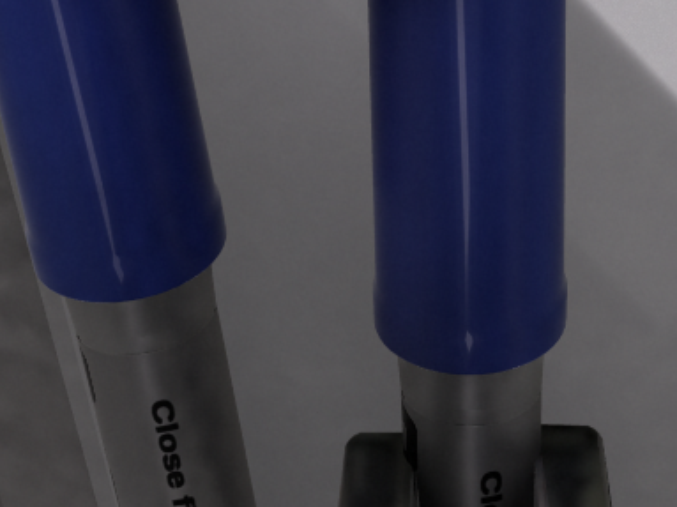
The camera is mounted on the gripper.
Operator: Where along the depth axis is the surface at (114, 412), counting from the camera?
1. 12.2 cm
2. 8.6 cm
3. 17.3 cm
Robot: 3
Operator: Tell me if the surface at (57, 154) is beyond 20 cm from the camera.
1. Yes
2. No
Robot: 2
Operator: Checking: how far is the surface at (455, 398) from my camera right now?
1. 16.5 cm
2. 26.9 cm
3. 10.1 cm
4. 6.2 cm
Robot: 1
